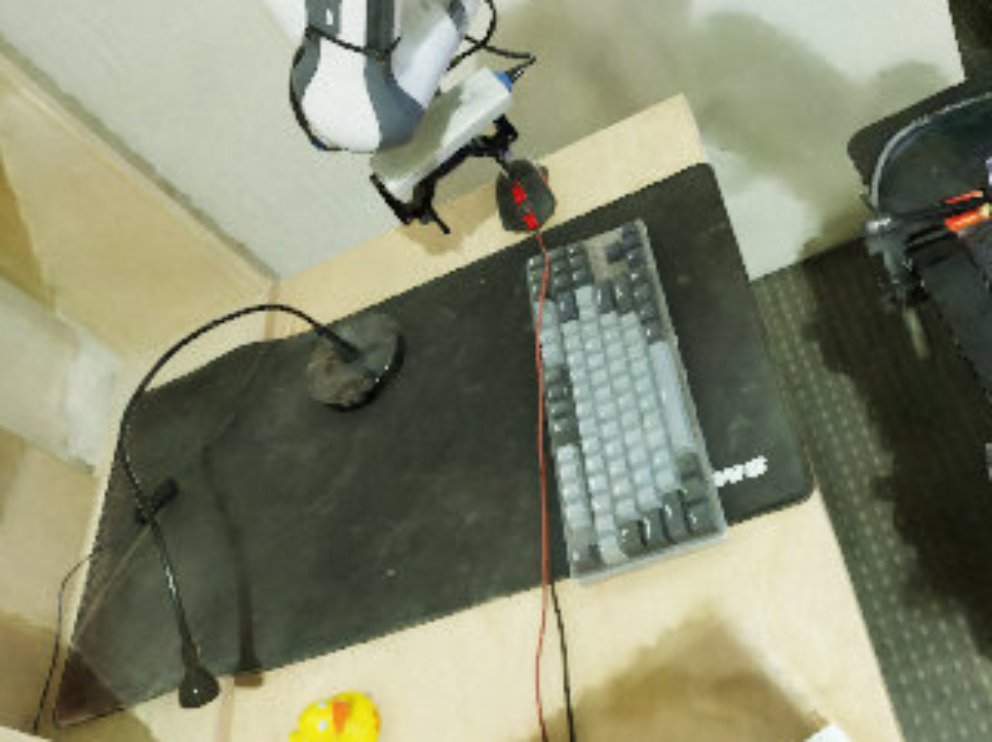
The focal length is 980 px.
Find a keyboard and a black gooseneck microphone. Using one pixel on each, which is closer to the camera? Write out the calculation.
Keyboard: pixel (608, 484), depth ≈ 82.4 cm
Black gooseneck microphone: pixel (380, 361), depth ≈ 106.6 cm
Depths: 82.4 < 106.6
Closer to the camera: keyboard
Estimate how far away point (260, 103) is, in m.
1.479
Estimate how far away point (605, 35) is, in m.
1.454
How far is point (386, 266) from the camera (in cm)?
119.7
